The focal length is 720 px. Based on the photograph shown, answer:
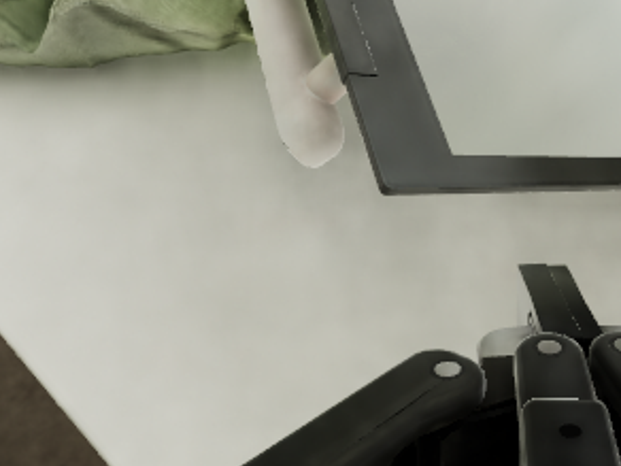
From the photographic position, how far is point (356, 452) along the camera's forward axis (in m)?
0.100

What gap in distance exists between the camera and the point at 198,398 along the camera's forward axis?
241 millimetres

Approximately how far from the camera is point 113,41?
290mm

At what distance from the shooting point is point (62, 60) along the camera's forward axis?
294mm

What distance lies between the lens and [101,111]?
29.3 centimetres

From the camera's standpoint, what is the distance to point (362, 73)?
21.1 cm

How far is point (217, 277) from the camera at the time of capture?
0.261 metres

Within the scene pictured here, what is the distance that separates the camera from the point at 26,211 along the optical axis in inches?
10.69

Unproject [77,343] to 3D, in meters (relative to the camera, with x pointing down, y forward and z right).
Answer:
(0.035, 0.249, -0.071)

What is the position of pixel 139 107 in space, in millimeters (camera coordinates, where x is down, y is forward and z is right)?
(-49, 295, -64)

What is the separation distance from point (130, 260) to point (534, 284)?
0.513 feet

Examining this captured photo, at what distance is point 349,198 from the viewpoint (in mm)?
278

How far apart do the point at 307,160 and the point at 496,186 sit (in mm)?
67

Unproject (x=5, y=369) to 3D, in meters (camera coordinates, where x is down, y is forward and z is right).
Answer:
(0.171, 1.015, -0.376)
